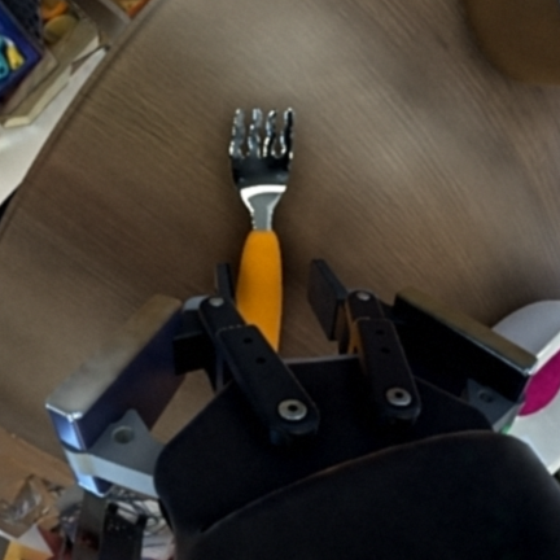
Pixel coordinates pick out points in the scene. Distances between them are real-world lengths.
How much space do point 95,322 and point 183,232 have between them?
2.62 inches

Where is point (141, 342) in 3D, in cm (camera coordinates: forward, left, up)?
(9.5, 3.6, -1.7)

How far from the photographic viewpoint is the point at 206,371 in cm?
12.6

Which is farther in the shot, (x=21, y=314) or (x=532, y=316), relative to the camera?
(x=532, y=316)

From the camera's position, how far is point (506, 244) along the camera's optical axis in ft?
0.69

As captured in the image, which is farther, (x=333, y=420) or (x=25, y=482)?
(x=25, y=482)

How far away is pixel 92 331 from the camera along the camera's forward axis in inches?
6.93

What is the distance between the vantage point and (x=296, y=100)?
151 mm

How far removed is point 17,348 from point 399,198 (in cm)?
21.9

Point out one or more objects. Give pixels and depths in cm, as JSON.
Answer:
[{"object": "steel pot", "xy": [533, 13], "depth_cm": 10.8}, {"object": "orange-handled fork", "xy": [266, 287], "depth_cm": 16.4}]

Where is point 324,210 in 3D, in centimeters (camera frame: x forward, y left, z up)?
(17.6, -2.1, 3.2)

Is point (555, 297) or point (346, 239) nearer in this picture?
point (346, 239)

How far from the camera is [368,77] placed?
153 mm

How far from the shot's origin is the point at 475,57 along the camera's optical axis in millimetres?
158

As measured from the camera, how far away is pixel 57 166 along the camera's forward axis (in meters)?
0.14

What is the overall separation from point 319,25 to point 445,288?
15.7 cm

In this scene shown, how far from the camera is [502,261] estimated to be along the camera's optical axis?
0.22 metres

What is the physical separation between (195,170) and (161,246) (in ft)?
0.13
